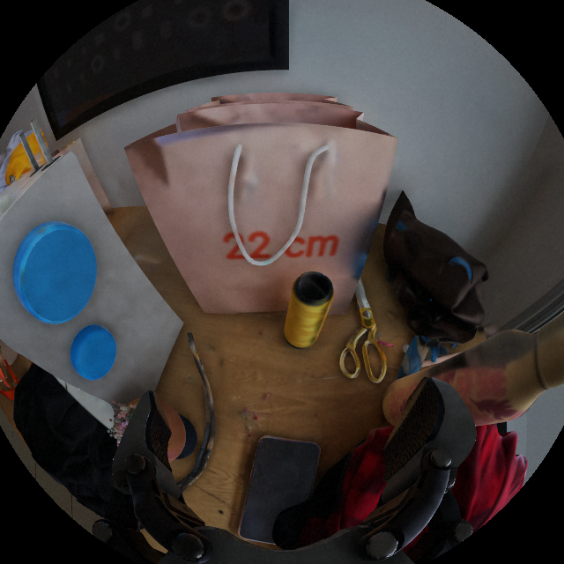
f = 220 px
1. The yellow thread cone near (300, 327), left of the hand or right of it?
The yellow thread cone near (300, 327)? right.
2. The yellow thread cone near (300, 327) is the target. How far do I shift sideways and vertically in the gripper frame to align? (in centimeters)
You'd move 1.9 centimeters to the right and 4.6 centimeters down.
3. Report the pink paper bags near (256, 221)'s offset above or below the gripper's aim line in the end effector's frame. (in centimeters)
Go 6.8 centimeters up.
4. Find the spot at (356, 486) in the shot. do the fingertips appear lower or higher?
In the shot, the fingertips appear higher than the spot at (356, 486).
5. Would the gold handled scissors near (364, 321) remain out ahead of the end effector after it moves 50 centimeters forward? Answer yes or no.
no
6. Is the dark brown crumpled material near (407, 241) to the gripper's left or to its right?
From what I can see, right.
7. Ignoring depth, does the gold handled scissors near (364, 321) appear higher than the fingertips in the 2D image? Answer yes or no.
Yes.
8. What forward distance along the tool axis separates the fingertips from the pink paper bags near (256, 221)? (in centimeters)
Looks like 13.1 centimeters.
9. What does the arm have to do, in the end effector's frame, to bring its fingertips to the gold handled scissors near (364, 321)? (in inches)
The TCP reaches the gold handled scissors near (364, 321) after a tool-frame translation of 5.0 inches to the right, 3.3 inches down and 7.7 inches forward.
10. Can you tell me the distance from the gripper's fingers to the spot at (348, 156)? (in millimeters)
176 millimeters from the fingertips.
